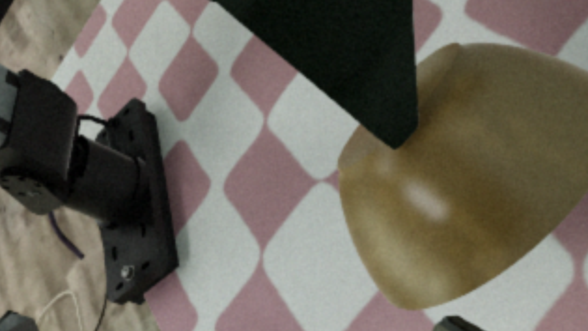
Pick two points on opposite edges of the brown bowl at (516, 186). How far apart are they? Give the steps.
True size ~ 10.2 cm
Opposite edges: (365, 267), (569, 63)
Size in the image = sqrt((569 - 365)**2 + (267 - 63)**2) = 288 px
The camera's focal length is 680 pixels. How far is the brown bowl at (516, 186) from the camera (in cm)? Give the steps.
Distance = focal length * true size / size in the image = 680 * 10.2 / 288 = 24.1 cm
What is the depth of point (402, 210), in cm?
24.1
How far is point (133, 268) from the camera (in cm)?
55.7
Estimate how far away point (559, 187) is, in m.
0.220
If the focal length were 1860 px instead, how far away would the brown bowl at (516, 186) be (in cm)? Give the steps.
Distance = focal length * true size / size in the image = 1860 * 10.2 / 288 = 65.9 cm
